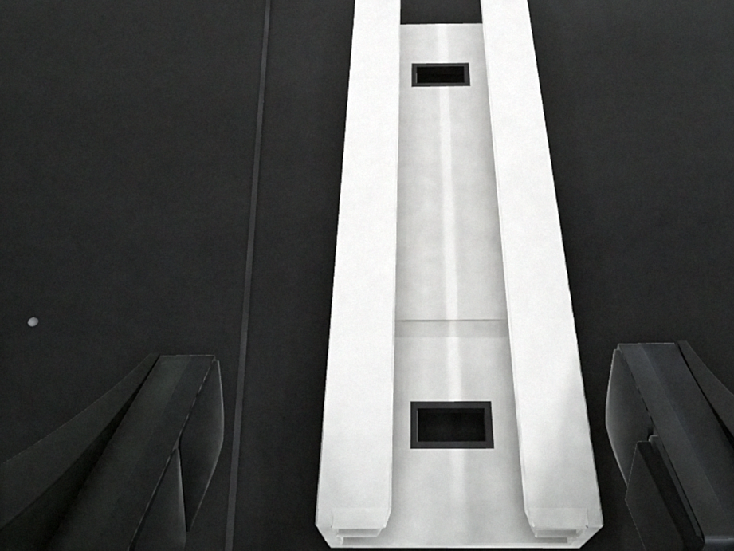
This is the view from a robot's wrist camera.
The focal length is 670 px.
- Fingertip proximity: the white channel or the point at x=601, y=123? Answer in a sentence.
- My pick is the white channel.
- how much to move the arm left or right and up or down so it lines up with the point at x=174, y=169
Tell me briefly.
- 6.6 cm left and 1.6 cm up in the gripper frame.
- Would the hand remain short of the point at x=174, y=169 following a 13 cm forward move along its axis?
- no
